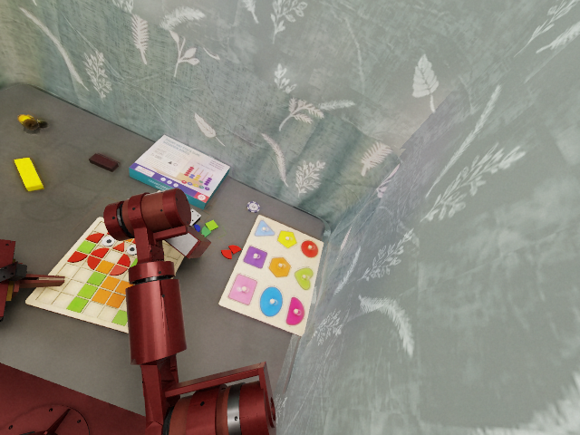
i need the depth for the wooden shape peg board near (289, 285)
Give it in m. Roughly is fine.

0.71m

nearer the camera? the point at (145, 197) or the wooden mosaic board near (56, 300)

The point at (145, 197)

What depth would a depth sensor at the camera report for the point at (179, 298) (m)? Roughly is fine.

0.36m

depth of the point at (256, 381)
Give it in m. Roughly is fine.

0.33m

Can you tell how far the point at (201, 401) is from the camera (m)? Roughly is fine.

0.31m

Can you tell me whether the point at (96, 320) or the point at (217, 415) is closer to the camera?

The point at (217, 415)

